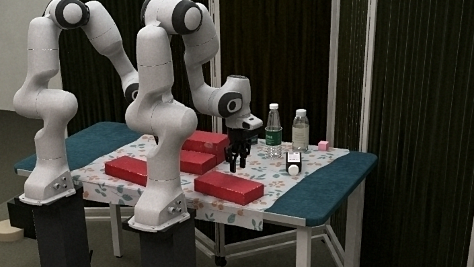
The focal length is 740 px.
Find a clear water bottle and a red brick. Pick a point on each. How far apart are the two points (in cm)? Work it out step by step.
Clear water bottle: pixel (275, 148), depth ≈ 296.7 cm
Red brick: pixel (208, 185), depth ≈ 268.9 cm
Gap across the image ≈ 34.4 cm
Depth gap = 296.7 - 268.9 = 27.8 cm
Distance = √(gap across the image² + depth gap²) = √(34.4² + 27.8²) = 44.2 cm
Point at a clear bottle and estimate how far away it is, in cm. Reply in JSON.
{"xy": [297, 141], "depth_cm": 301.5}
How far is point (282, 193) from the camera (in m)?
2.678
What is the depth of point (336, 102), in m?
3.500
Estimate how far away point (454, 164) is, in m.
2.766
